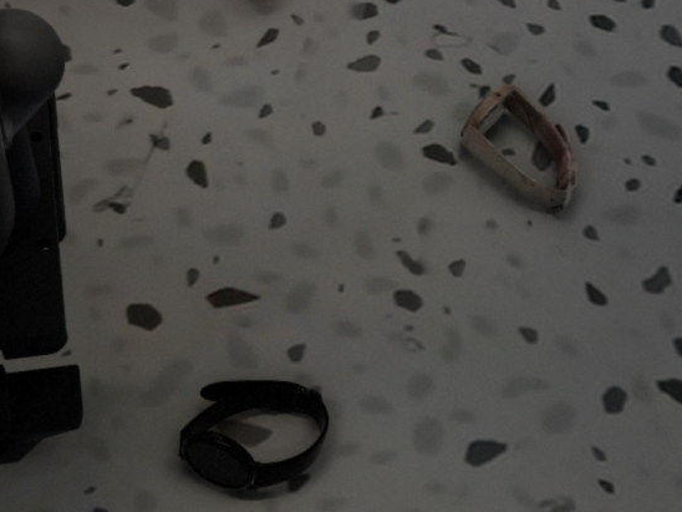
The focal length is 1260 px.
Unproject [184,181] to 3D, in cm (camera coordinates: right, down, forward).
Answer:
(-8.3, -4.0, 67.1)

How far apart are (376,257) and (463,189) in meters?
0.07

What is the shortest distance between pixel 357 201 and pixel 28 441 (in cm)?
28.8

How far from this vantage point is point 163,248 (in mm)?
648

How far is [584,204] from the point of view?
2.231 ft

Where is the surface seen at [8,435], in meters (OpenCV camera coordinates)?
(-0.101, 0.054, 0.380)

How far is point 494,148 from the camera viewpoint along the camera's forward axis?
66.4cm

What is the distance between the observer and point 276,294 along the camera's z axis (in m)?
0.64

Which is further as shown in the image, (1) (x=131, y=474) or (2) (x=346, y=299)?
(2) (x=346, y=299)

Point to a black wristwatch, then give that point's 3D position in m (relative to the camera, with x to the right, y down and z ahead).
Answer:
[207,454], at (-0.060, 0.089, 0.565)

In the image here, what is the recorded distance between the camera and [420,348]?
62.8 cm

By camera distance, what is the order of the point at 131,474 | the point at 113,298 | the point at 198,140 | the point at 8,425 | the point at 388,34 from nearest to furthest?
the point at 8,425 < the point at 131,474 < the point at 113,298 < the point at 198,140 < the point at 388,34

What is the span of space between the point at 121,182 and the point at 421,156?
0.16 metres

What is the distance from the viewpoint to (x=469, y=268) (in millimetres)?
654

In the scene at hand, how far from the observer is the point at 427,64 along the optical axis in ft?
2.38

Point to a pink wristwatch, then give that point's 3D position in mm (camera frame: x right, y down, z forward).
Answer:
[471, 140], at (70, -62, 674)

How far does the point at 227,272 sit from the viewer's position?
25.32 inches

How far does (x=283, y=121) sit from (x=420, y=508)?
0.23m
